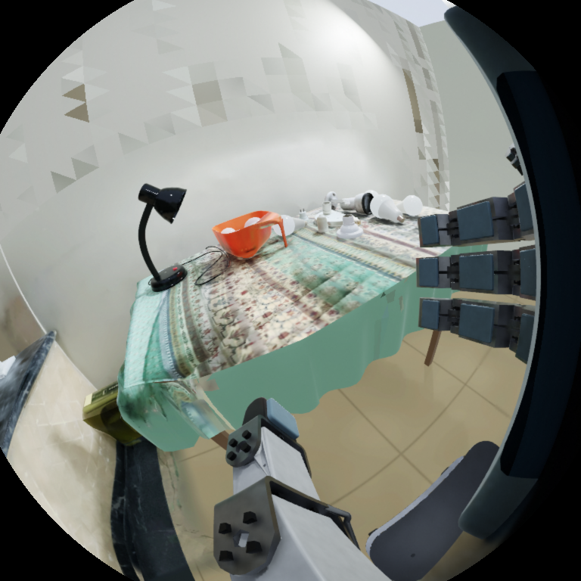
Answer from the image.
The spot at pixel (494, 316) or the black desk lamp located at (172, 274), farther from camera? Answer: the black desk lamp located at (172, 274)
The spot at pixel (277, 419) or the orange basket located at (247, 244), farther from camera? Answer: the orange basket located at (247, 244)
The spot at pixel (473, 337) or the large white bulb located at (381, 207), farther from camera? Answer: the large white bulb located at (381, 207)
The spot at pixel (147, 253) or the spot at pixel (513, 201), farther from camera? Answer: the spot at pixel (147, 253)
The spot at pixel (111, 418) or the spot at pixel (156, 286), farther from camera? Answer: the spot at pixel (111, 418)
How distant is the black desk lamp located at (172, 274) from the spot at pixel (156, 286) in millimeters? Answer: 72 mm
